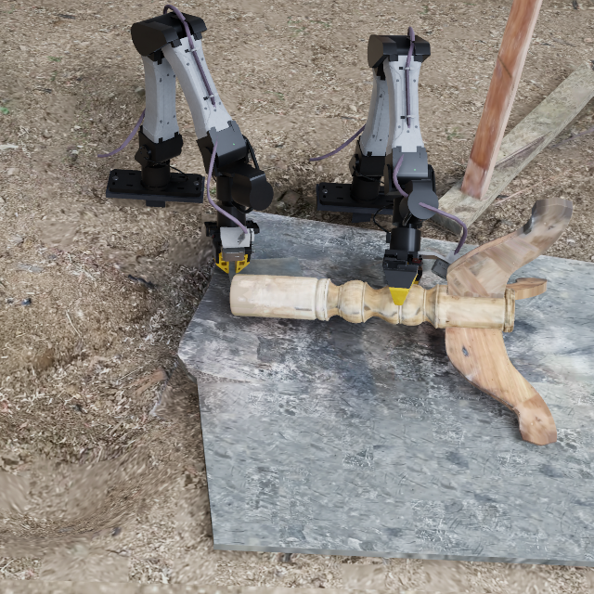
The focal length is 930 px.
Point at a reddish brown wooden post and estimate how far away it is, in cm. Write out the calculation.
Location: (521, 28)
Opposite edges: (487, 93), (513, 101)
Apparent size = √((513 - 487)² + (101 - 93)²) = 27 px
Real size ≈ 5.8 cm
Depth = focal length · real size / apparent size = 930 · 5.8 / 27 = 199.8 cm
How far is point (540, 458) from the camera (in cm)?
161.0
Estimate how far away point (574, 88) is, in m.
2.500
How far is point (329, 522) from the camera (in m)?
1.480
